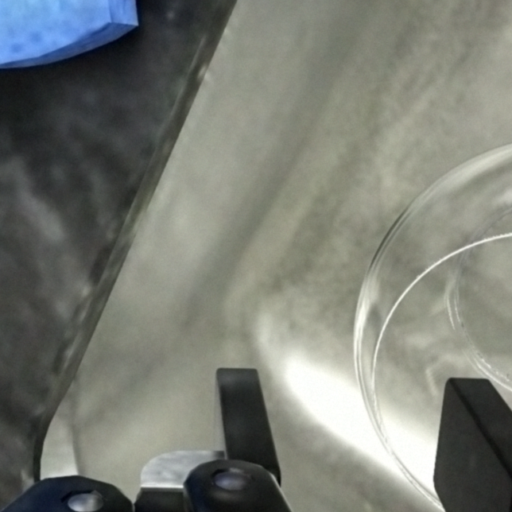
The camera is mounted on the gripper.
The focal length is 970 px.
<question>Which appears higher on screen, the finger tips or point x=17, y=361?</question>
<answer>point x=17, y=361</answer>
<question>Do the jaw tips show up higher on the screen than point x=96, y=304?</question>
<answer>no</answer>
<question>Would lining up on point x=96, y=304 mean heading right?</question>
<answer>no</answer>
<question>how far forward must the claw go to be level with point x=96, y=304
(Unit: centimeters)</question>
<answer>9.1 centimeters</answer>
